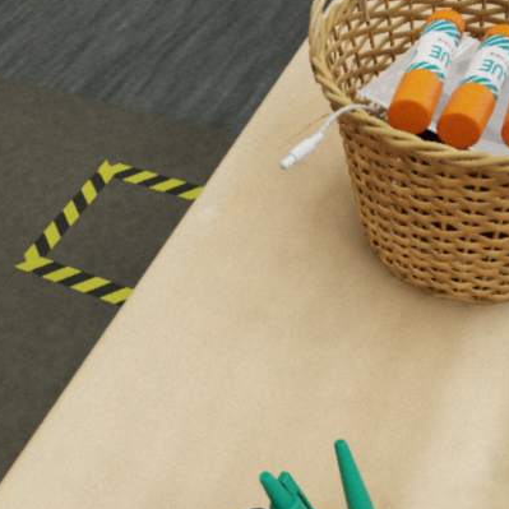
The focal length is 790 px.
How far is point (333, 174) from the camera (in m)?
0.491
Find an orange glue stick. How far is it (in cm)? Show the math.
Location: (435, 45)
Edge pixels: (419, 39), (455, 52)
Size in the image = √((455 - 419)² + (52 - 39)²) = 38 px
True size ≈ 1.8 cm
Depth = focal length · true size / size in the image = 790 · 1.8 / 38 = 37.4 cm
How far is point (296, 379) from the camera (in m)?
0.395
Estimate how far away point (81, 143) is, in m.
2.118
